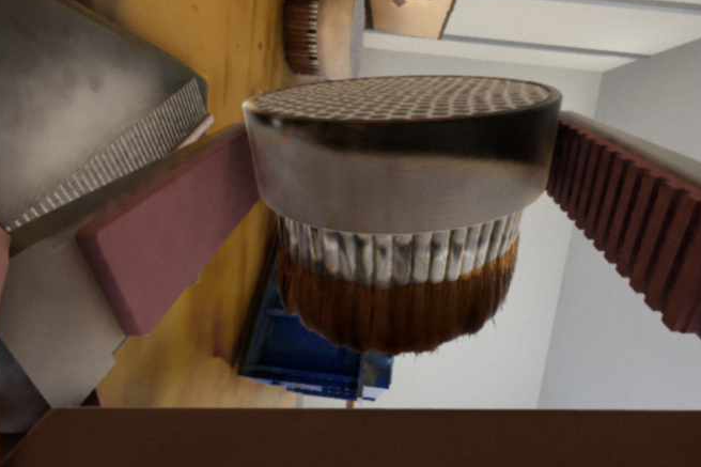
Query: Robot, how far forward along the tool axis is the metal comb located at column 196, row 127 from your fingertips?
Result: 4.9 cm
Query: Left or right: which way must the jaws travel to line up with the metal comb located at column 196, row 127?
Result: left
